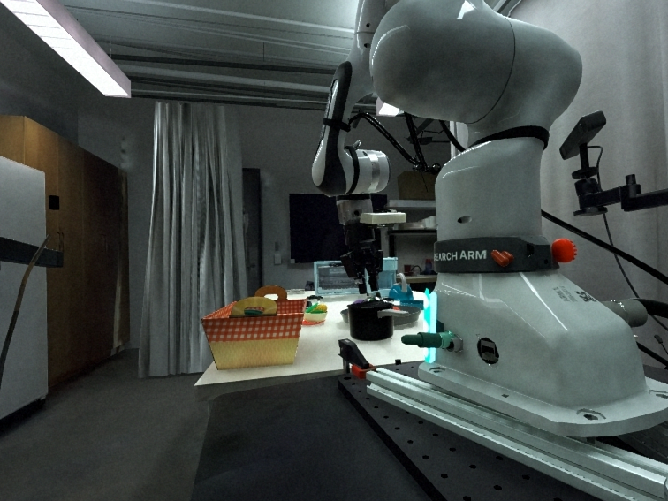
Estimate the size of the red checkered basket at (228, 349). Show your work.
Real span ~ 16.8 cm
Edge pixels: (204, 331), (302, 323)
Apparent span = sqrt((302 - 204)**2 + (331 - 323)**2) = 98 px
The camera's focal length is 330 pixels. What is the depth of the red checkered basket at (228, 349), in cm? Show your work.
Distance from the camera = focal length * real span / apparent span = 330 * 16.8 / 98 = 56.6 cm
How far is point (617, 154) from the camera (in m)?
1.329
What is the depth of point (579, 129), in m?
0.618
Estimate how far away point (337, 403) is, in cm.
40.2
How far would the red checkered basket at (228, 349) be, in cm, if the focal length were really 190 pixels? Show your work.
Distance from the camera = focal length * real span / apparent span = 190 * 16.8 / 98 = 32.6 cm
